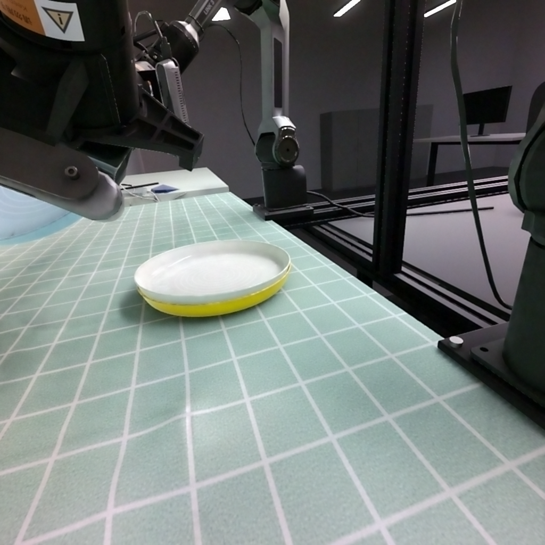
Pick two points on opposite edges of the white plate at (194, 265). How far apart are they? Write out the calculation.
True span ~ 18.3 cm
Edge pixels: (135, 283), (290, 260)
Span in the image = sqrt((290 - 135)**2 + (283 - 260)**2) = 157 px
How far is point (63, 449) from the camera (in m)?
0.188
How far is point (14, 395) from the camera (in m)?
0.236
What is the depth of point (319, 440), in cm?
18.1
